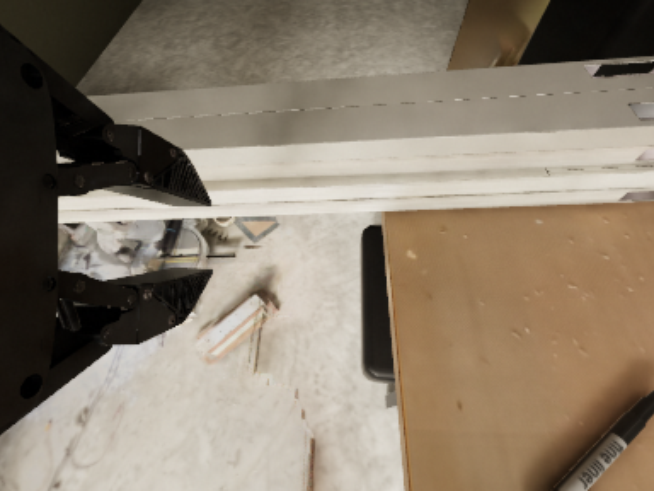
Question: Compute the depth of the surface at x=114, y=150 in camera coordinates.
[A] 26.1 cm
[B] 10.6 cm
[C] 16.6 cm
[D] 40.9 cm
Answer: B

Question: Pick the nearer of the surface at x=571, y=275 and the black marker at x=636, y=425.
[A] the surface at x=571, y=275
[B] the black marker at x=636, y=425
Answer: B

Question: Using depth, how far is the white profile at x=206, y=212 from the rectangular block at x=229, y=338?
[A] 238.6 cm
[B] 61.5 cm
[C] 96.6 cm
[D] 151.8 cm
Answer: C

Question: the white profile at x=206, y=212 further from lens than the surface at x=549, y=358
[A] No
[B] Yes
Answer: B

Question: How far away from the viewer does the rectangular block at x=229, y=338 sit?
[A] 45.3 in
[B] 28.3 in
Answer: A

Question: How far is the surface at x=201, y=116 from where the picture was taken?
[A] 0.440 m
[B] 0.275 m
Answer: B

